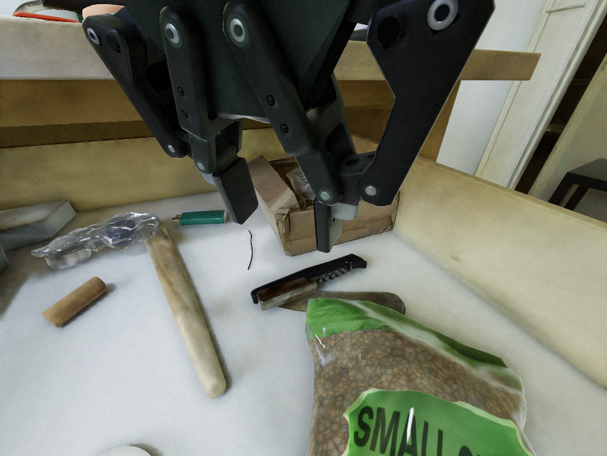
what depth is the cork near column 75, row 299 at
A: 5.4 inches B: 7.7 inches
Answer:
B: 7.7 inches
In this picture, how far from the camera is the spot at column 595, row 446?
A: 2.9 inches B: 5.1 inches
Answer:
B: 5.1 inches
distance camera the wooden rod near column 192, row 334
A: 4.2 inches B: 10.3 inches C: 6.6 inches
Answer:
C: 6.6 inches
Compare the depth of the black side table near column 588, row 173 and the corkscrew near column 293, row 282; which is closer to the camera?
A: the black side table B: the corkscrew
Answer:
B: the corkscrew
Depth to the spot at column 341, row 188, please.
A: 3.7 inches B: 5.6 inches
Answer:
A: 3.7 inches
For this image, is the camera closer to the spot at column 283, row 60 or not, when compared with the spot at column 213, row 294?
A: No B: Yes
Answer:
B: Yes
